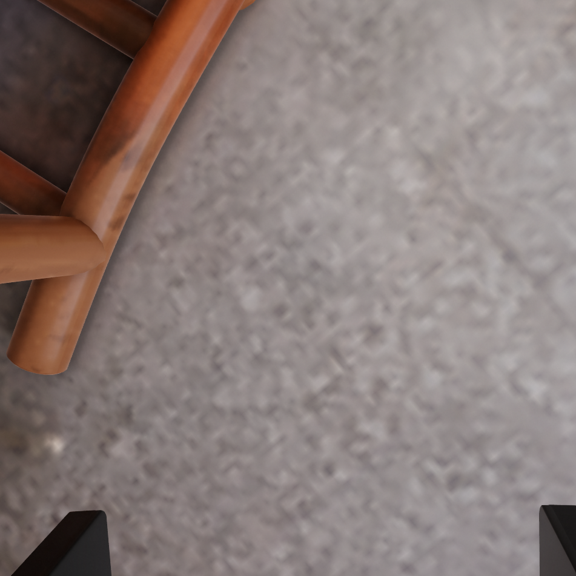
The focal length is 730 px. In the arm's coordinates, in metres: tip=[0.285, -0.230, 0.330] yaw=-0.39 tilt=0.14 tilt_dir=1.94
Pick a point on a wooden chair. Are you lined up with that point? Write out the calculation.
Wooden chair: at (31, 245)
Where the gripper would land: (407, 342)
Gap right in the picture ~ -0.186 m
Gap up in the picture ~ 0.066 m
Picture right, in the arm's axes = (cos(yaw), sin(yaw)) = (cos(-0.39), sin(-0.39)) = (0.925, -0.380)
Picture up, in the arm's axes = (-sin(yaw), cos(yaw)) = (0.380, 0.925)
Move = gap right * picture right + gap up * picture up = -0.186 * (0.925, -0.380) + 0.066 * (0.380, 0.925) = (-0.147, 0.132) m
New position = tip + move = (0.285, -0.230) + (-0.147, 0.132) = (0.138, -0.098) m
Distance to move = sqrt((-0.147)**2 + 0.132**2) = 0.198 m
Lined up (within 0.02 m)? 0.198 >= 0.02, so no
